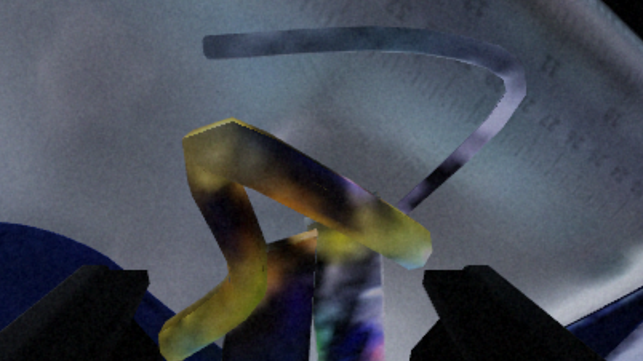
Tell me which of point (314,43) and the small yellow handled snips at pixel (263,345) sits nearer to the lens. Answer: Point (314,43)
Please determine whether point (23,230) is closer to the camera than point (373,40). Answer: No
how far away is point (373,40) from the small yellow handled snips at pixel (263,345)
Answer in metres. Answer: 0.056 m
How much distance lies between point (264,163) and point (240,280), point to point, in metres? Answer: 0.020 m
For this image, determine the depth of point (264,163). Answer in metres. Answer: 0.045 m
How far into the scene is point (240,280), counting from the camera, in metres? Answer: 0.054 m
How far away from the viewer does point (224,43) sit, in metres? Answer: 0.043 m
